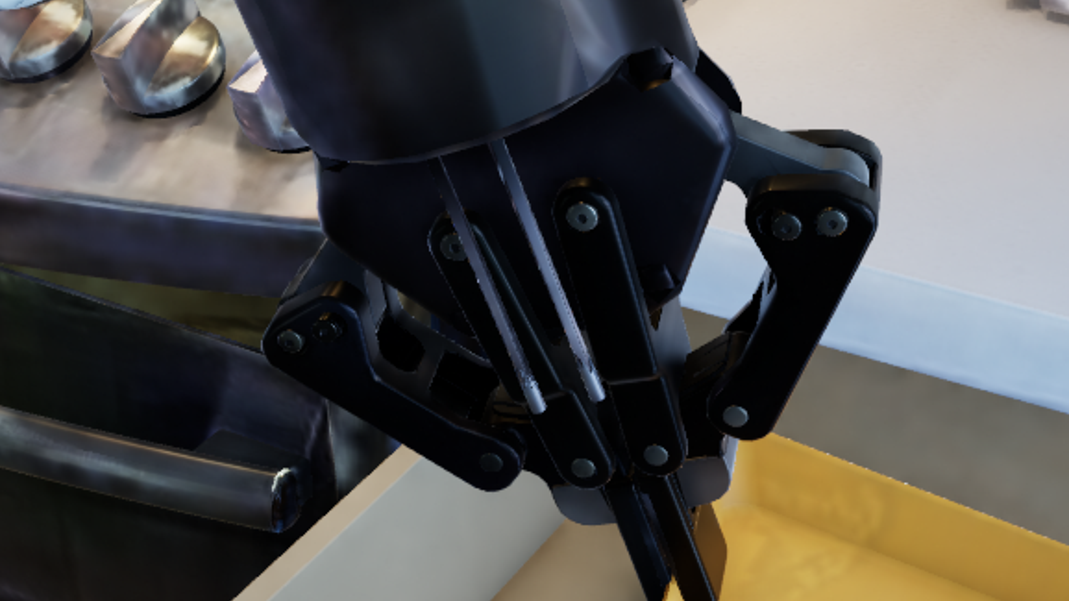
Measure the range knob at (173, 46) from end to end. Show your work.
Physical span ≈ 5.2 cm
Opposite edges: (109, 90), (211, 22)
Span in the image = √((211 − 109)² + (90 − 22)²) = 123 px
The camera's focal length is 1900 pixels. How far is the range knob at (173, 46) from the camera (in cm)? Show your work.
Depth = focal length × physical span ÷ span in the image = 1900 × 5.2 ÷ 123 = 80.3 cm
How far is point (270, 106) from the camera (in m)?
0.733
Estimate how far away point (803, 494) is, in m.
0.443
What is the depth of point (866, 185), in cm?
34.6
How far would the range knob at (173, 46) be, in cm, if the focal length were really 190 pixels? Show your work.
Depth = focal length × physical span ÷ span in the image = 190 × 5.2 ÷ 123 = 8.0 cm
